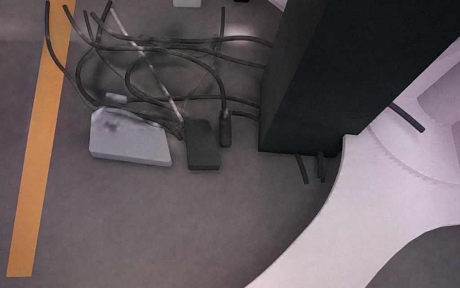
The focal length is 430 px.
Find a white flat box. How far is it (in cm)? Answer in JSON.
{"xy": [105, 138], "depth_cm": 71.5}
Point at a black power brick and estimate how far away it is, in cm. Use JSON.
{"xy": [208, 150], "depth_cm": 72.4}
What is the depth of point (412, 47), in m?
0.439
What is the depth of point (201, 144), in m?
0.727
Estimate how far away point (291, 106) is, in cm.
58.4
